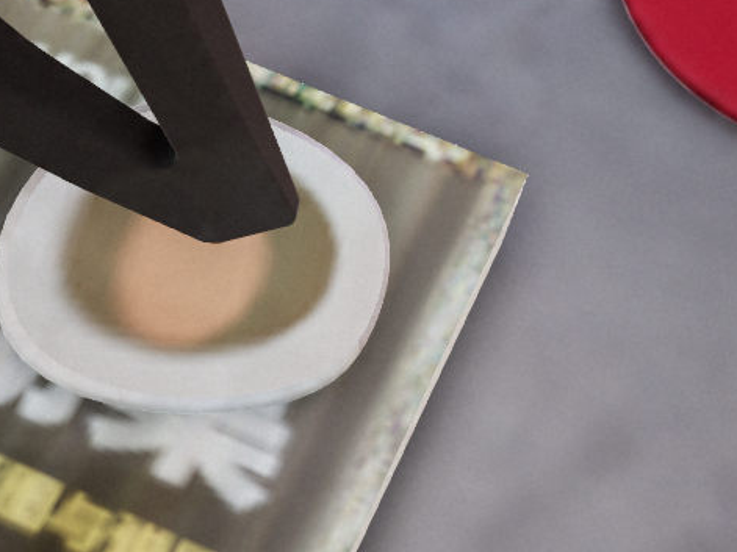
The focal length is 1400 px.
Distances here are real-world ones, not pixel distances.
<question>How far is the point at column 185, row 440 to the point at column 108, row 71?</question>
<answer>6.5 cm.</answer>
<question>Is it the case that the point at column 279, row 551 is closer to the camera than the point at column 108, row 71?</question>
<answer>Yes.</answer>
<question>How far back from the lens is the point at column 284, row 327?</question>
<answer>20.4 cm.</answer>
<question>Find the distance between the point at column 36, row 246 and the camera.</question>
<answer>20.7 cm.</answer>
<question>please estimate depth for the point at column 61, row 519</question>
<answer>19.1 cm.</answer>
